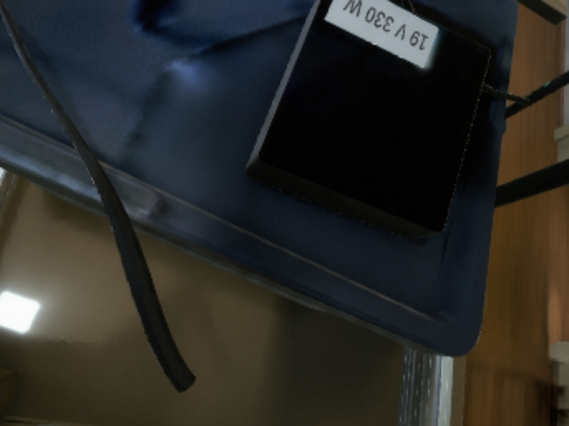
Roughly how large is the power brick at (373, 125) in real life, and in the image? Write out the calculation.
True size ≈ 13.5 cm
Edge pixels: (339, 211), (419, 15)
Size in pixels = √((419 - 339)² + (211 - 15)²) = 212 px
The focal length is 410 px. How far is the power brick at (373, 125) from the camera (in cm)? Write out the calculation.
Distance = focal length × true size / size in pixels = 410 × 13.5 / 212 = 26.1 cm
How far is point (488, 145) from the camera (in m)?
0.314
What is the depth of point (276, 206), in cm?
25.1
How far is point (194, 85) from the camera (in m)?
0.244
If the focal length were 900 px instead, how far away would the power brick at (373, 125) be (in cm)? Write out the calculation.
Distance = focal length × true size / size in pixels = 900 × 13.5 / 212 = 57.3 cm
